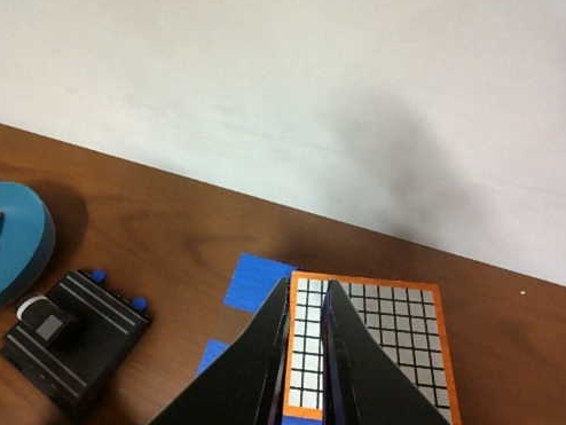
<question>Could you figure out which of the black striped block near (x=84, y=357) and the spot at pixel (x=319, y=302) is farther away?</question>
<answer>the black striped block near (x=84, y=357)</answer>
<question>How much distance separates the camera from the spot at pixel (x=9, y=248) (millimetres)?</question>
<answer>405 mm</answer>
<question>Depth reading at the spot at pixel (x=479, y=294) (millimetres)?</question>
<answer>361 mm</answer>
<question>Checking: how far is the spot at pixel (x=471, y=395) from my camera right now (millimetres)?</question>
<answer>308 mm</answer>
